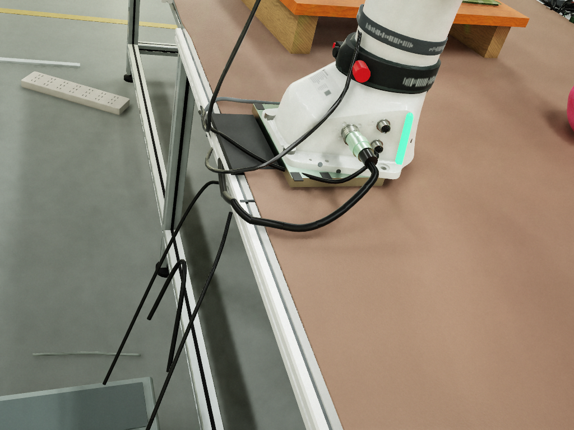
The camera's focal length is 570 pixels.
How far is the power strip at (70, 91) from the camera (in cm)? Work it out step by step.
Actual size ≈ 41.1 cm
Edge pixels: (24, 78), (127, 107)
Size in the image = √((127 - 24)² + (107 - 78)²) = 107 px
Distance from the camera = focal length · actual size / size in the image = 570 · 41.1 / 107 = 218.9 cm
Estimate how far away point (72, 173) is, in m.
1.855
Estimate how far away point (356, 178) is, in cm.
73.6
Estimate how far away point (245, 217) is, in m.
0.640
